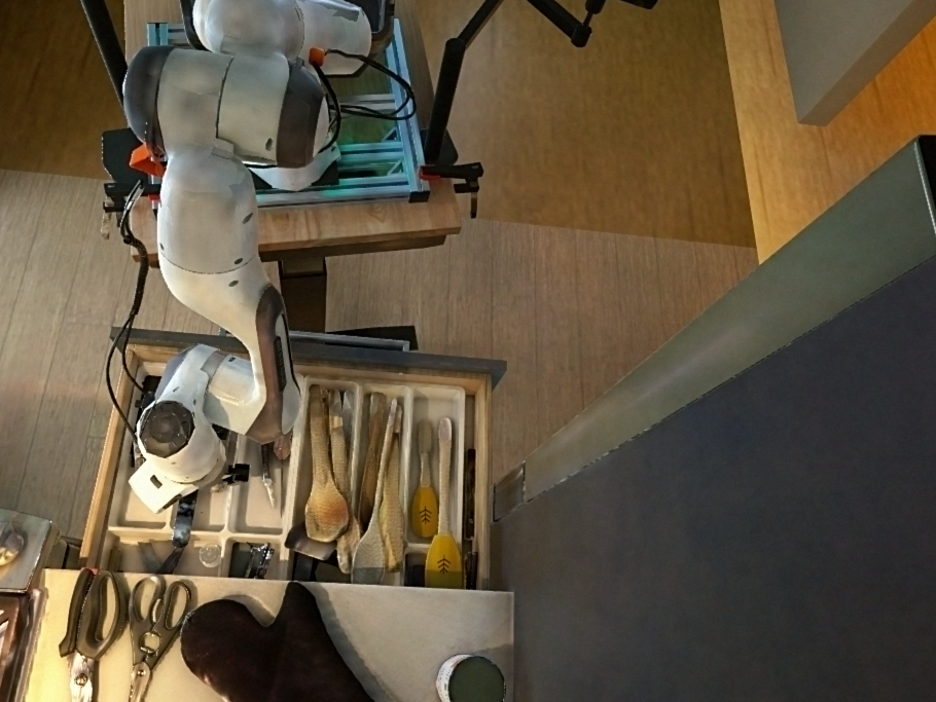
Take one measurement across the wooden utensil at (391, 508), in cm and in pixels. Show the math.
True span: about 23.6 cm
Edges: (391, 432), (391, 573)
Span in pixels = 573 - 432 = 141 px
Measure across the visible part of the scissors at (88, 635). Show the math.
True span: about 6.4 cm
Edges: (67, 629), (113, 642)
Span in pixels = sqrt((113 - 67)^2 + (642 - 629)^2) = 48 px
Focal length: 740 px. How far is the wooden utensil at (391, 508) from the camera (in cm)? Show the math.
Depth = focal length * true span / span in pixels = 740 * 23.6 / 141 = 123.9 cm
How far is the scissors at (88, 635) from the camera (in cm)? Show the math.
Depth = focal length * true span / span in pixels = 740 * 6.4 / 48 = 98.7 cm
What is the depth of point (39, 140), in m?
2.31
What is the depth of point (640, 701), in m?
0.63
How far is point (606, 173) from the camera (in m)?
2.54
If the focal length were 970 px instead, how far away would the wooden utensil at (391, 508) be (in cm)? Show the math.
Depth = focal length * true span / span in pixels = 970 * 23.6 / 141 = 162.4 cm
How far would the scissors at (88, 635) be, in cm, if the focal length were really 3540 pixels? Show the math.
Depth = focal length * true span / span in pixels = 3540 * 6.4 / 48 = 472.0 cm
